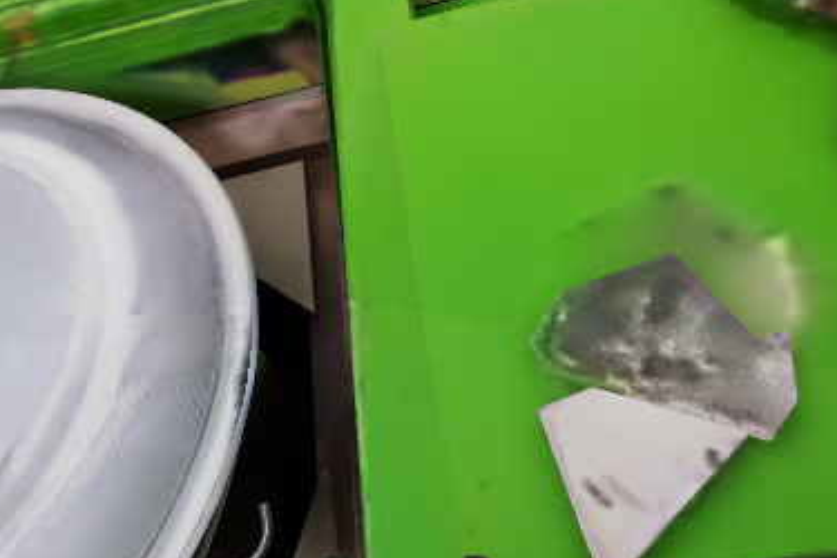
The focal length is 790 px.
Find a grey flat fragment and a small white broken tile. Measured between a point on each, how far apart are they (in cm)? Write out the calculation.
Grey flat fragment: at (641, 340), depth ≈ 21.3 cm
Small white broken tile: at (621, 445), depth ≈ 19.8 cm
Offset across the image ≈ 2.7 cm
Depth offset = 21.3 - 19.8 = 1.5 cm
Straight-line distance = sqrt(offset across the image^2 + depth offset^2) = sqrt(2.7^2 + 1.5^2) = 3.1 cm
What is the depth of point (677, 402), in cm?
20.2
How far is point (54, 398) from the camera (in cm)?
21.6
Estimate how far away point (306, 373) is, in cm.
55.6
